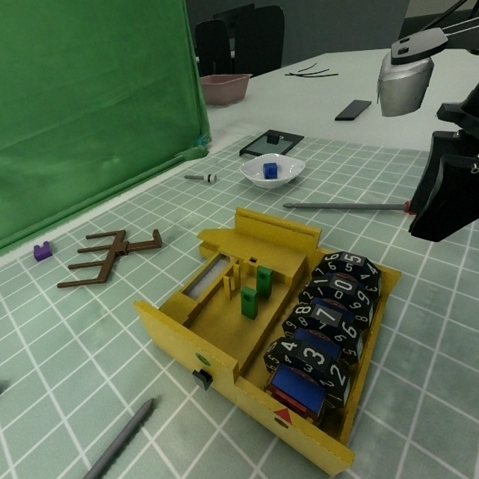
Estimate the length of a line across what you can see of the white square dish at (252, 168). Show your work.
Actual size ≈ 12.6 cm
Opposite edges: (240, 170), (302, 170)
Size in the image = 302 − 240 = 62 px
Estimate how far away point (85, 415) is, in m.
0.235
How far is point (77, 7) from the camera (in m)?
0.415
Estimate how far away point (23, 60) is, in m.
0.395
